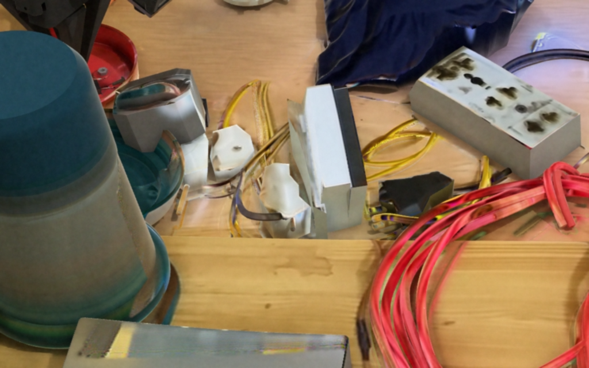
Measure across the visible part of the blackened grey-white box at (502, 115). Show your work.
Real size ≈ 11.1 cm
Edge pixels: (428, 70), (566, 155)
Size in the image = √((566 − 428)² + (155 − 70)²) = 162 px
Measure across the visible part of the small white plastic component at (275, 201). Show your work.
Real size ≈ 2.7 cm
Edge pixels: (260, 204), (301, 198)
Size in the image = √((301 − 260)² + (204 − 198)²) = 41 px
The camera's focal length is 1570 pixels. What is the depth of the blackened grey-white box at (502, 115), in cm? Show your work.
Distance = focal length × real size ÷ size in the image = 1570 × 11.1 ÷ 162 = 107.6 cm
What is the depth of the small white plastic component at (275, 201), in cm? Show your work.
Distance = focal length × real size ÷ size in the image = 1570 × 2.7 ÷ 41 = 103.4 cm
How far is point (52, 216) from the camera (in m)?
0.85
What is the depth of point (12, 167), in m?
0.81
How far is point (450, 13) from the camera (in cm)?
109.5
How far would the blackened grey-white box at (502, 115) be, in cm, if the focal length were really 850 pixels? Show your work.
Distance = focal length × real size ÷ size in the image = 850 × 11.1 ÷ 162 = 58.2 cm
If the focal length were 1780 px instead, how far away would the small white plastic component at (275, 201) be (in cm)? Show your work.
Distance = focal length × real size ÷ size in the image = 1780 × 2.7 ÷ 41 = 117.2 cm
